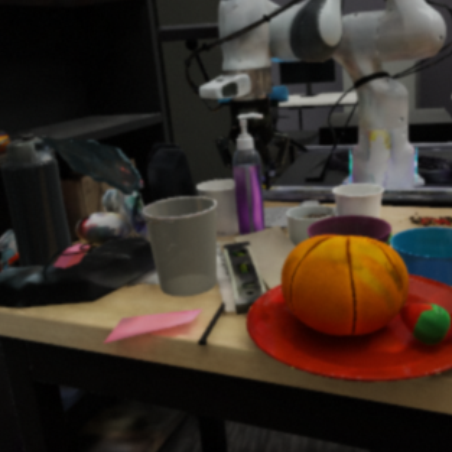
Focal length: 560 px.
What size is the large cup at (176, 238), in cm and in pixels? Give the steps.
Physical size ≈ 14.3 cm
Opposite edges: (176, 198), (176, 296)
Size in the image = 296 − 198 = 98 px
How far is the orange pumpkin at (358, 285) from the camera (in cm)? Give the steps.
Physical size ≈ 13.4 cm
Opposite edges: (281, 285), (408, 285)
Size in the image = 408 − 281 = 127 px
Depth = focal length × physical size / size in the image = 560 × 13.4 / 127 = 59.1 cm
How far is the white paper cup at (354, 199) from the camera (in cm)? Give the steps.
Physical size ≈ 6.9 cm
Opposite edges: (335, 199), (381, 201)
Size in the image = √((381 − 335)² + (201 − 199)²) = 46 px
Depth = focal length × physical size / size in the image = 560 × 6.9 / 46 = 84.0 cm
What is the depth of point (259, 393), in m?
0.644
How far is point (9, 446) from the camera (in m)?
1.274
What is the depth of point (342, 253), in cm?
57.5
